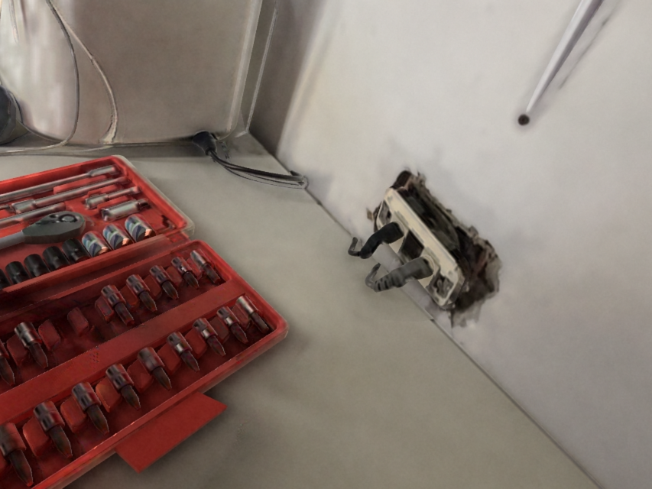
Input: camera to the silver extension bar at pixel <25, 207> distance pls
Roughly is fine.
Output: 17 inches
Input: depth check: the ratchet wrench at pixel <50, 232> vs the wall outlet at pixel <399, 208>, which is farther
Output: The wall outlet
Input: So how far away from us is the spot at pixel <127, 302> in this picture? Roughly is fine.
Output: 16 inches
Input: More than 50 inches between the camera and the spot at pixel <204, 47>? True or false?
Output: False
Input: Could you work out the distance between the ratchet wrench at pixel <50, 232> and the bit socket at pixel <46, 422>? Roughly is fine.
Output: 7 inches
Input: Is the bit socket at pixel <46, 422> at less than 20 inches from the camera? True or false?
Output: True
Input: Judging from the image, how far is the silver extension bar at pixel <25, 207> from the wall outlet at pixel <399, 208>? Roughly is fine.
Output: 13 inches
